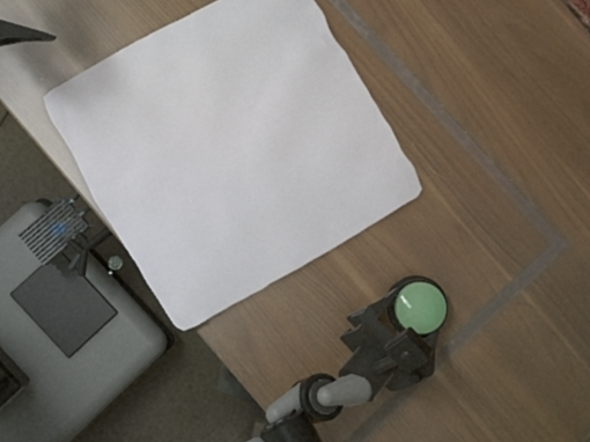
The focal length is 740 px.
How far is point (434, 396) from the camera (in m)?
1.05
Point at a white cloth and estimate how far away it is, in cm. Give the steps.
Pixel: (275, 134)
Edges: (107, 218), (357, 73)
Size in the image = √((357 − 107)² + (218 − 73)²) = 289 px
True size ≈ 41.8 cm
Depth = focal length × true size / size in the image = 740 × 41.8 / 289 = 107.0 cm
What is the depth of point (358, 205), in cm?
107.2
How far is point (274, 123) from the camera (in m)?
1.07
